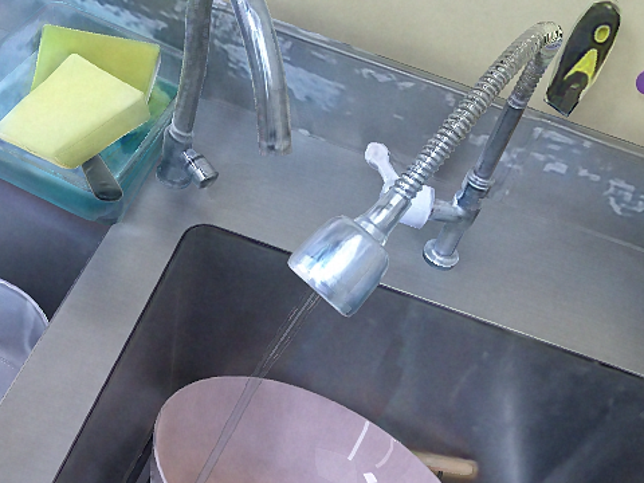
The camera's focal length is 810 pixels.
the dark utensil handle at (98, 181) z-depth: 611 mm.
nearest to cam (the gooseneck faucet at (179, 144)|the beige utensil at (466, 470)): The gooseneck faucet.
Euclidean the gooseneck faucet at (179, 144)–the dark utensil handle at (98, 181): 111 mm.
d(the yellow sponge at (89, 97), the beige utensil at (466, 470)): 536 mm.
